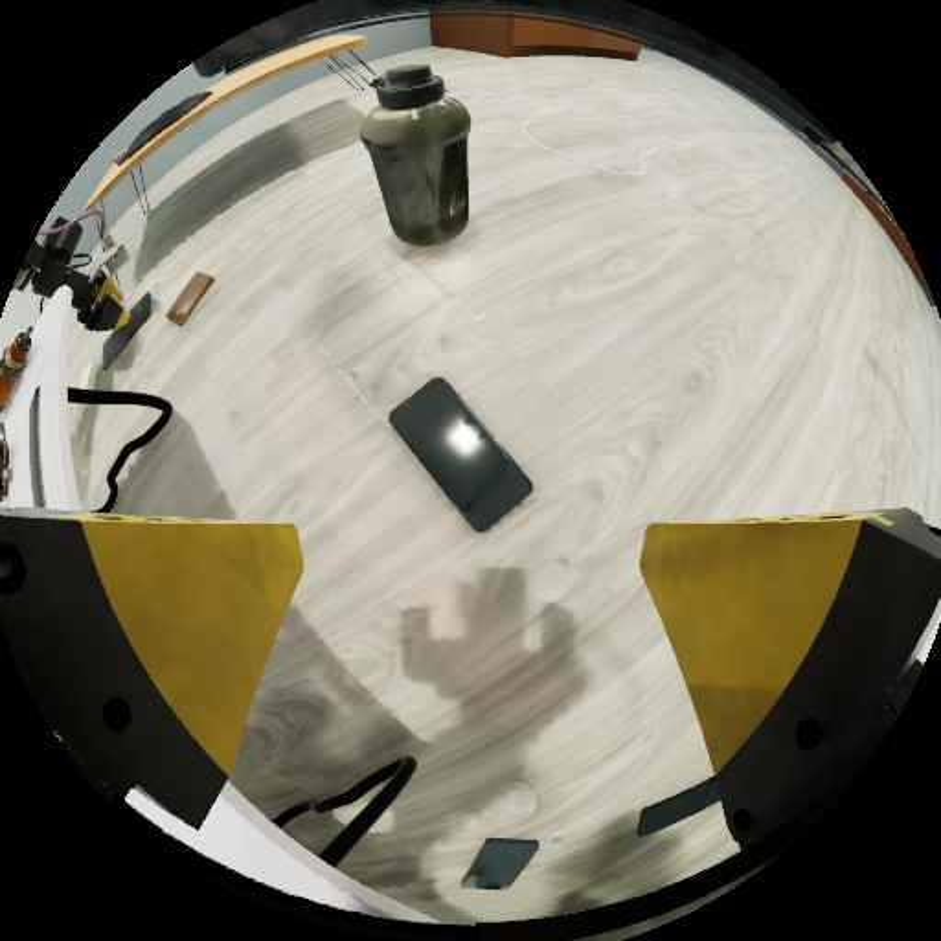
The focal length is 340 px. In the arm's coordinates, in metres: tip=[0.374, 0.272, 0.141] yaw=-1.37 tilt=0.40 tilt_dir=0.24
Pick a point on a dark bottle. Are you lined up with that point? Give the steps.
Dark bottle: at (419, 212)
Spot straight below the gripper: (475, 530)
Error right in the image ≈ -0.059 m
Error up in the image ≈ 0.340 m
Image right, in the arm's axes = (cos(yaw), sin(yaw)) = (cos(-1.37), sin(-1.37)) = (0.199, -0.980)
Image up, in the arm's axes = (-sin(yaw), cos(yaw)) = (0.980, 0.199)
Move = error right × image right + error up × image up = -0.059 × (0.199, -0.980) + 0.340 × (0.980, 0.199) = (0.321, 0.125) m
New position = tip + move = (0.374, 0.272) + (0.321, 0.125) = (0.695, 0.397) m
Distance to move = √(0.321² + 0.125²) = 0.344 m
Lined up (within 0.02 m)? 0.344 ≥ 0.02, so no
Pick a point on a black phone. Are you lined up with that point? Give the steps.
Black phone: at (502, 482)
Spot straight below the gripper: (475, 530)
Error right in the image ≈ 0.025 m
Error up in the image ≈ 0.044 m
Image right, in the arm's axes = (cos(yaw), sin(yaw)) = (cos(-1.37), sin(-1.37)) = (0.199, -0.980)
Image up, in the arm's axes = (-sin(yaw), cos(yaw)) = (0.980, 0.199)
Move = error right × image right + error up × image up = 0.025 × (0.199, -0.980) + 0.044 × (0.980, 0.199) = (0.048, -0.016) m
New position = tip + move = (0.374, 0.272) + (0.048, -0.016) = (0.422, 0.256) m
Distance to move = √(0.048² + (-0.016)²) = 0.051 m
Lined up (within 0.02 m)? 0.051 ≥ 0.02, so no
